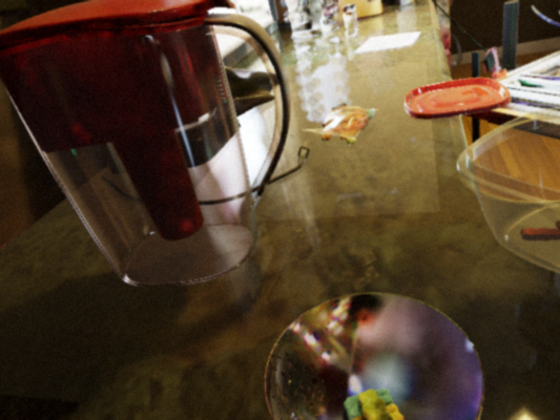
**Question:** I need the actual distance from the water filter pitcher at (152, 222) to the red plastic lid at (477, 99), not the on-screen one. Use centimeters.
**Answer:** 55.6 centimeters

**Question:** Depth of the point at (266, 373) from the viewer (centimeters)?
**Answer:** 25.5 centimeters

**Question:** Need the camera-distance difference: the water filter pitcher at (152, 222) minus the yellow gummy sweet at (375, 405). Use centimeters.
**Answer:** 13.0 centimeters

